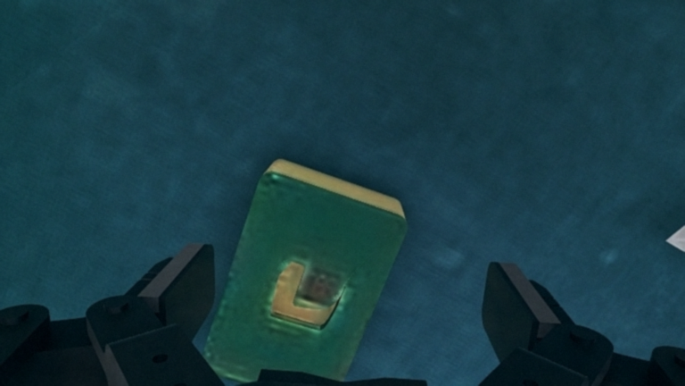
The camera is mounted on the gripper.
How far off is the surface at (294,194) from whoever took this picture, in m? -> Roughly 0.210 m.
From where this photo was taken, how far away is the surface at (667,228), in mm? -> Somewhere near 244 mm.
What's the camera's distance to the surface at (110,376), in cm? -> Close to 8.4 cm.
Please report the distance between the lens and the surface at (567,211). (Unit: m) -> It's 0.244 m away.
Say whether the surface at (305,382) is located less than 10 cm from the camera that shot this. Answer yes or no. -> Yes.
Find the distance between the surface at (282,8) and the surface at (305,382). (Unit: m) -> Just about 0.185 m.
